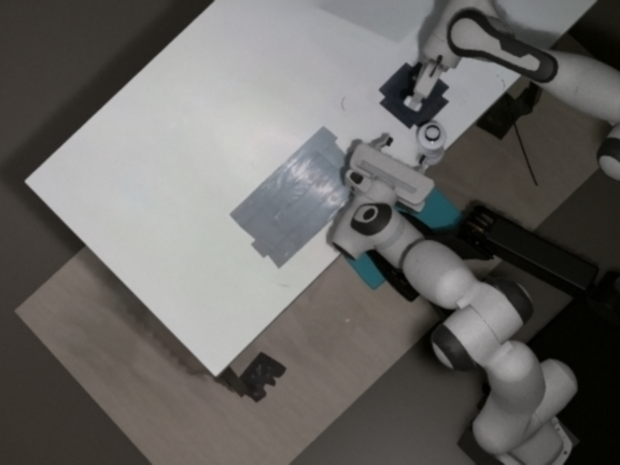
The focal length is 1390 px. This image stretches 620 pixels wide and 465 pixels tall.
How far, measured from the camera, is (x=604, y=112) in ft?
9.345

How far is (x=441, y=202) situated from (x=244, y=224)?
932mm

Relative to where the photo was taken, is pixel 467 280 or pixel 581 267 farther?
pixel 581 267

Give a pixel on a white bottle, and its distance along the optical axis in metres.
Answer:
(428,141), 3.241 metres

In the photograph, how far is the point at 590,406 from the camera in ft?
11.844

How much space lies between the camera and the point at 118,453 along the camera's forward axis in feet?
13.258

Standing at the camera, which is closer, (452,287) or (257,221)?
(452,287)

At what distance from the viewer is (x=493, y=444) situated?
2.965 meters

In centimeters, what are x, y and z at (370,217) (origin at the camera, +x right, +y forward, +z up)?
(13.3, 303.9, 3.2)

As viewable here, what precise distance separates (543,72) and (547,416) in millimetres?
730

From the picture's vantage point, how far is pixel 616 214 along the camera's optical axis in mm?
4124

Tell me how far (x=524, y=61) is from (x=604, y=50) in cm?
144.6

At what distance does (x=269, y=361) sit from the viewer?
4077 mm

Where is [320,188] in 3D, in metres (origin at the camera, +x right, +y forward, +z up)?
(0.025, 3.396, 0.106)

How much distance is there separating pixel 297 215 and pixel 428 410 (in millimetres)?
924

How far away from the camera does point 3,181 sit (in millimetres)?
4253

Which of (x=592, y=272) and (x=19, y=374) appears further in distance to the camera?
(x=19, y=374)

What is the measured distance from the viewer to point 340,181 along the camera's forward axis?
3397 millimetres
